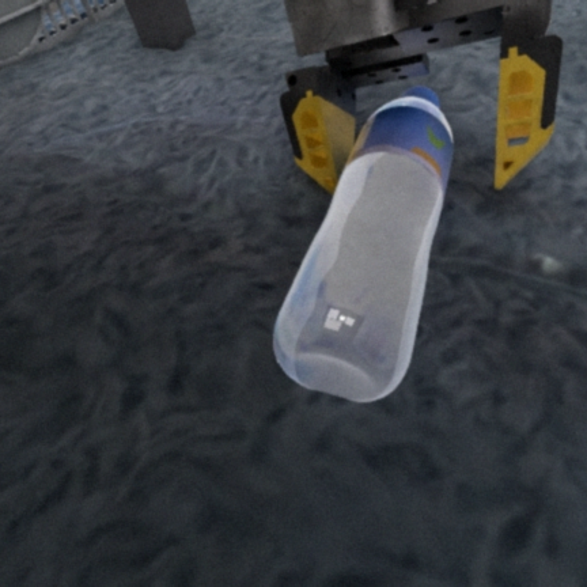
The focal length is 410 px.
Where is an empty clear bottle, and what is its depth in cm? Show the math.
Pixel: (372, 223)
Edge pixels: (319, 231), (427, 260)
Apparent size = sqrt((427 - 319)**2 + (260 - 231)**2) = 112 px
Physical size ~ 5.1 cm
Distance = focal length * physical size / apparent size = 410 * 5.1 / 112 = 18.7 cm
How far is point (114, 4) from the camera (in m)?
0.521
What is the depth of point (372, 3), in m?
0.148
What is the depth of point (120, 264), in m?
0.240
